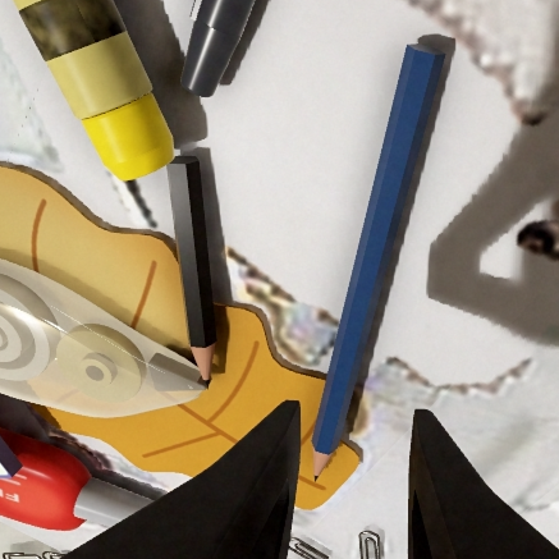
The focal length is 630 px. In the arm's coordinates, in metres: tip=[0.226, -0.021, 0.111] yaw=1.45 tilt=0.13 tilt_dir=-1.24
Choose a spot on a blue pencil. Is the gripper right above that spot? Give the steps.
Blue pencil: pixel (343, 358)
Where the gripper would land: (388, 302)
Error right in the image ~ -0.010 m
Error up in the image ~ -0.012 m
Image right, in the arm's axes = (cos(yaw), sin(yaw)) = (cos(1.45), sin(1.45)) = (0.121, 0.993)
Image up, in the arm's axes = (-sin(yaw), cos(yaw)) = (-0.993, 0.121)
Move = error right * image right + error up * image up = -0.010 * (0.121, 0.993) + (-0.012) * (-0.993, 0.121) = (0.011, -0.011) m
Target = tip + move = (0.226, -0.021) + (0.011, -0.011) = (0.237, -0.032) m
Distance to move = sqrt(0.011**2 + (-0.011)**2) = 0.016 m
Lined up (within 0.02 m)? 0.016 < 0.02, so yes
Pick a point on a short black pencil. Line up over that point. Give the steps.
Short black pencil: pixel (179, 179)
Where the gripper would land: (388, 302)
Error right in the image ~ -0.048 m
Error up in the image ~ 0.030 m
Image right, in the arm's axes = (cos(yaw), sin(yaw)) = (cos(1.45), sin(1.45)) = (0.121, 0.993)
Image up, in the arm's axes = (-sin(yaw), cos(yaw)) = (-0.993, 0.121)
Move = error right * image right + error up * image up = -0.048 * (0.121, 0.993) + 0.030 * (-0.993, 0.121) = (-0.036, -0.044) m
Target = tip + move = (0.226, -0.021) + (-0.036, -0.044) = (0.190, -0.065) m
Distance to move = sqrt((-0.036)**2 + (-0.044)**2) = 0.057 m
Lined up to begin with (within 0.02 m)? 0.057 >= 0.02, so no
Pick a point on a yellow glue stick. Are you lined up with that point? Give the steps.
Yellow glue stick: pixel (86, 47)
Where the gripper would land: (388, 302)
Error right in the image ~ -0.059 m
Error up in the image ~ 0.060 m
Image right, in the arm's axes = (cos(yaw), sin(yaw)) = (cos(1.45), sin(1.45)) = (0.121, 0.993)
Image up, in the arm's axes = (-sin(yaw), cos(yaw)) = (-0.993, 0.121)
Move = error right * image right + error up * image up = -0.059 * (0.121, 0.993) + 0.060 * (-0.993, 0.121) = (-0.067, -0.051) m
Target = tip + move = (0.226, -0.021) + (-0.067, -0.051) = (0.159, -0.072) m
Distance to move = sqrt((-0.067)**2 + (-0.051)**2) = 0.084 m
Lined up (within 0.02 m)? 0.084 >= 0.02, so no
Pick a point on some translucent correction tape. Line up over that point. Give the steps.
Translucent correction tape: pixel (50, 351)
Where the gripper would land: (388, 302)
Error right in the image ~ -0.087 m
Error up in the image ~ -0.019 m
Image right, in the arm's axes = (cos(yaw), sin(yaw)) = (cos(1.45), sin(1.45)) = (0.121, 0.993)
Image up, in the arm's axes = (-sin(yaw), cos(yaw)) = (-0.993, 0.121)
Move = error right * image right + error up * image up = -0.087 * (0.121, 0.993) + (-0.019) * (-0.993, 0.121) = (0.008, -0.089) m
Target = tip + move = (0.226, -0.021) + (0.008, -0.089) = (0.234, -0.110) m
Distance to move = sqrt(0.008**2 + (-0.089)**2) = 0.089 m
Lined up to begin with (within 0.02 m)? 0.089 >= 0.02, so no
